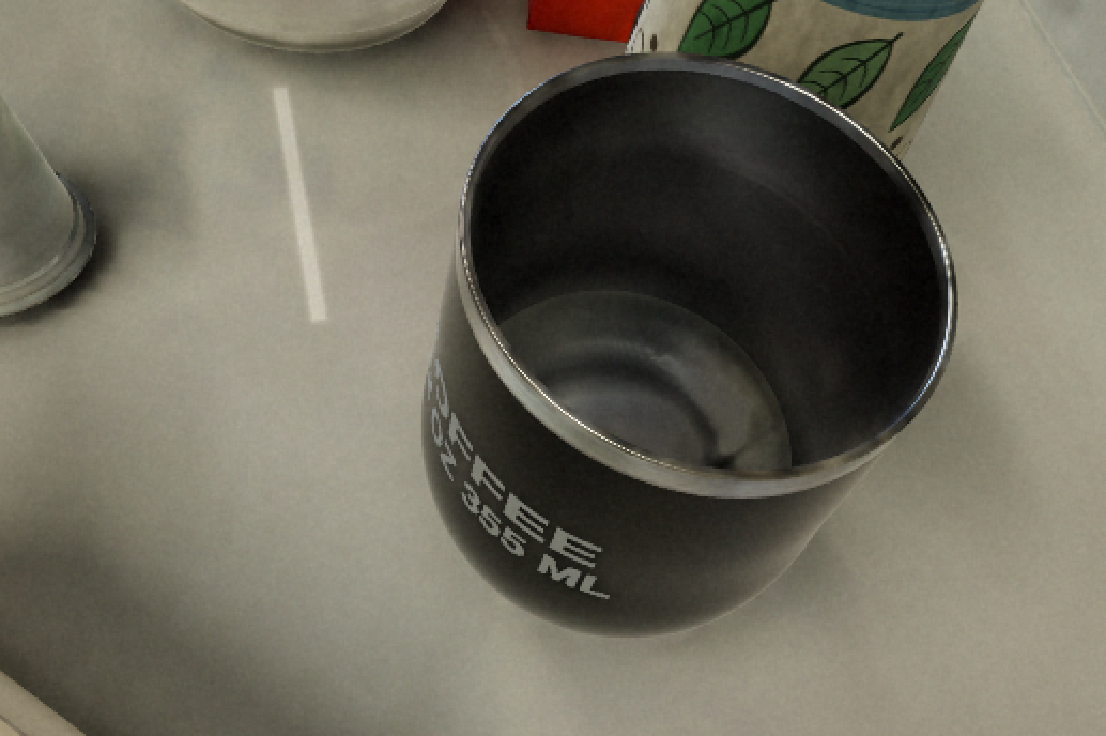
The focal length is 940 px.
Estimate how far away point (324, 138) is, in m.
0.282
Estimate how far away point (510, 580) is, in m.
0.180
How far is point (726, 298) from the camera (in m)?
0.224
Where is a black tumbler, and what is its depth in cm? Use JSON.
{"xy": [595, 347], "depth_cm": 23.8}
